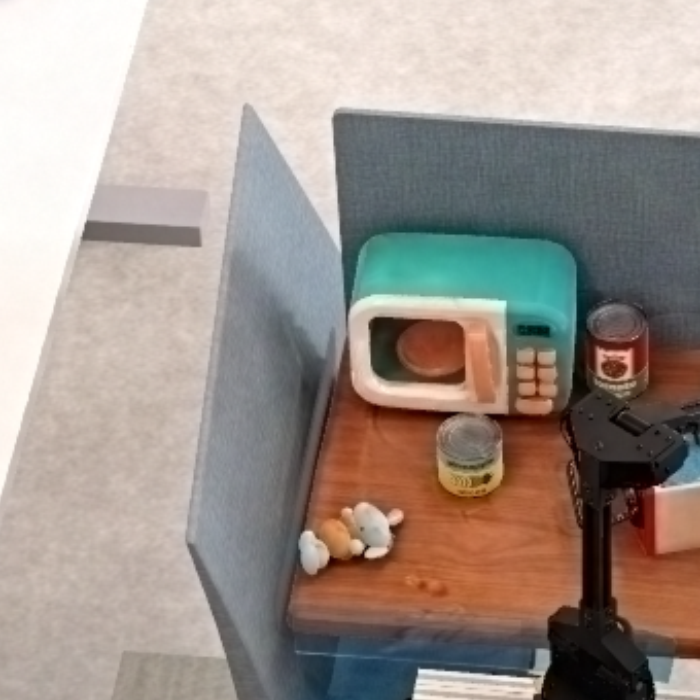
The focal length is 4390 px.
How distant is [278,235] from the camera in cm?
448.9

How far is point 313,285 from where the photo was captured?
4549 mm

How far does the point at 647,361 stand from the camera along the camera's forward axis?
439.3cm

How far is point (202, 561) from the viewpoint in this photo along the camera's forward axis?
4089 mm

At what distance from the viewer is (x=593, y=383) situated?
4397 mm

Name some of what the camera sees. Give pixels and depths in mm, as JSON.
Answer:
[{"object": "drawer", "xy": [678, 521], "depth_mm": 4219}, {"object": "tin can", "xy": [474, 458], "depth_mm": 4277}]

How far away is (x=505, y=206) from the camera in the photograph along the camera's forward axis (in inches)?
171.44

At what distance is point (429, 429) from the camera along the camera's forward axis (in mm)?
4385

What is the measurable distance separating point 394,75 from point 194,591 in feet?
3.111

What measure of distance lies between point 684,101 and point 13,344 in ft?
5.112

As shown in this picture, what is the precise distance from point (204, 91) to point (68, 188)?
1.228 meters

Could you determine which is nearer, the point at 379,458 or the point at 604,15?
the point at 379,458

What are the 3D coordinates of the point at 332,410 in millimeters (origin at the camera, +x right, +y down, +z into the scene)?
(-18, 61, 4414)

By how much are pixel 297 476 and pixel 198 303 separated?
112.6 centimetres

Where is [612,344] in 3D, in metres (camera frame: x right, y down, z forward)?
(0.260, -0.005, 4.344)

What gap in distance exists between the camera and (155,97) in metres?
5.781
